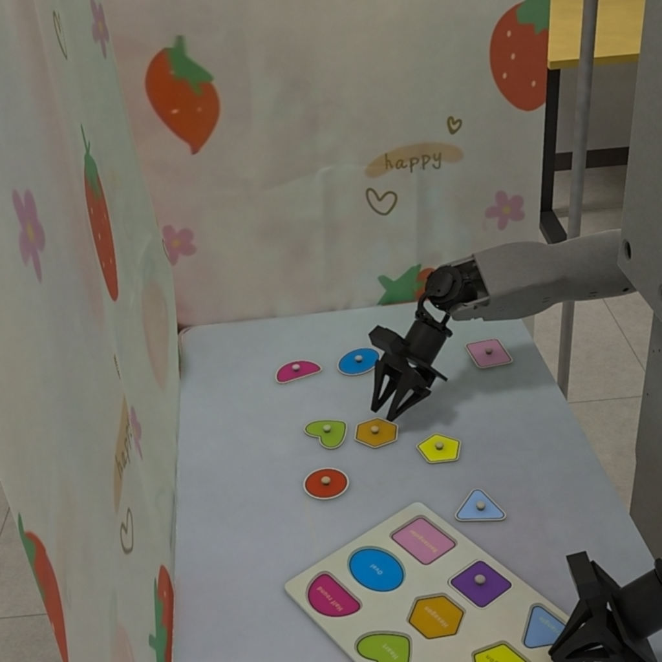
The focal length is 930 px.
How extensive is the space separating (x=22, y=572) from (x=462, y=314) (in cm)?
140.7

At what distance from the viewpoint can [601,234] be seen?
1452 mm

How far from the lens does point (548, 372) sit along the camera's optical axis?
153.5 centimetres

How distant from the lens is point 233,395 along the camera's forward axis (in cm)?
154.6

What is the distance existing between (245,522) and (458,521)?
292mm

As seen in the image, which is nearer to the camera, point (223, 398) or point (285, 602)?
point (285, 602)

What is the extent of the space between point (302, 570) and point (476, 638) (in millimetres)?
244

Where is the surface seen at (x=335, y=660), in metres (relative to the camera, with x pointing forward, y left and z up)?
(1.090, -0.005, -0.386)

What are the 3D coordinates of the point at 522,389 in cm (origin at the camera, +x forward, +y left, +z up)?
(150.1, -30.8, -9.4)

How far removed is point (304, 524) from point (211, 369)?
425mm

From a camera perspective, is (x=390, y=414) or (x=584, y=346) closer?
(x=390, y=414)

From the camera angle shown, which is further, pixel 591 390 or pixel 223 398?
pixel 591 390

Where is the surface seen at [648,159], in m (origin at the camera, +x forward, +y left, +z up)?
(1.115, -0.381, 0.206)

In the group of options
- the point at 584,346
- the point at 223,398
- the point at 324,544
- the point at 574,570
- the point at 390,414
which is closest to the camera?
the point at 574,570

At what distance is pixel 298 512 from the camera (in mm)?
1301

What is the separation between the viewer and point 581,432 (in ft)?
4.592

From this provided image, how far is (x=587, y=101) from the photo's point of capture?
1.619 m

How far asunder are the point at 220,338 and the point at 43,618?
900 mm

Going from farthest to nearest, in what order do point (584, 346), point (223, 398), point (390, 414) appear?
point (584, 346)
point (223, 398)
point (390, 414)

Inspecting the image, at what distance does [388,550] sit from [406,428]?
26.1cm

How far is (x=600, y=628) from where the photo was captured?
1.000 metres

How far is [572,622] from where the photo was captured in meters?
1.036

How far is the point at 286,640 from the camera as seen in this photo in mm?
1120
